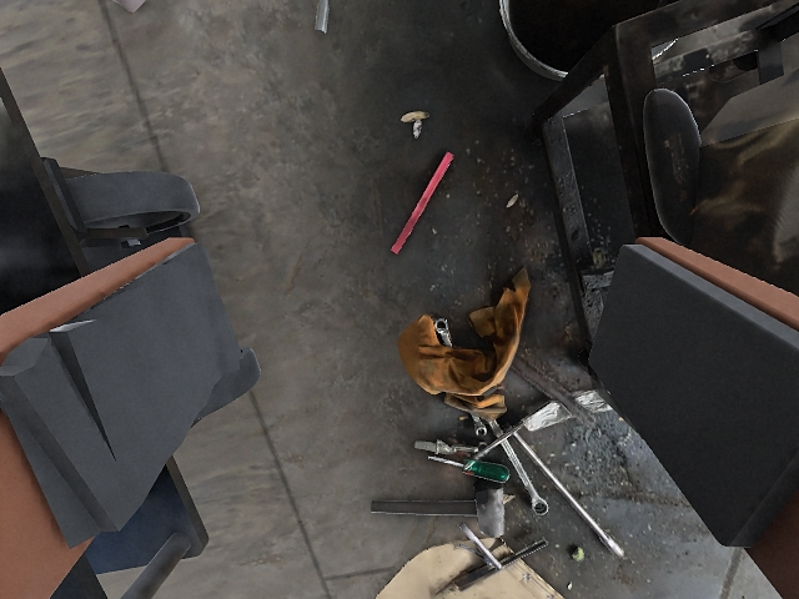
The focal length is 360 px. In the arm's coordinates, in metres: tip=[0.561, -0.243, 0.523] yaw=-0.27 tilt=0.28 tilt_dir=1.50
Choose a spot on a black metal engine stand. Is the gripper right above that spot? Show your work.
Black metal engine stand: at (623, 84)
Where the gripper would land: (426, 234)
Offset right in the image ≈ 0.147 m
Offset up in the image ≈ 0.117 m
Image right, in the arm's axes = (cos(yaw), sin(yaw)) = (cos(-0.27), sin(-0.27)) = (0.964, -0.267)
Image up, in the arm's axes = (-sin(yaw), cos(yaw)) = (0.267, 0.964)
Move = offset right * image right + offset up * image up = 0.147 * (0.964, -0.267) + 0.117 * (0.267, 0.964) = (0.173, 0.074) m
Goal = tip + move = (0.561, -0.243) + (0.173, 0.074) = (0.734, -0.169) m
Distance to move = sqrt(0.173^2 + 0.074^2) = 0.188 m
Lined up (within 0.02 m)? 0.188 >= 0.02, so no
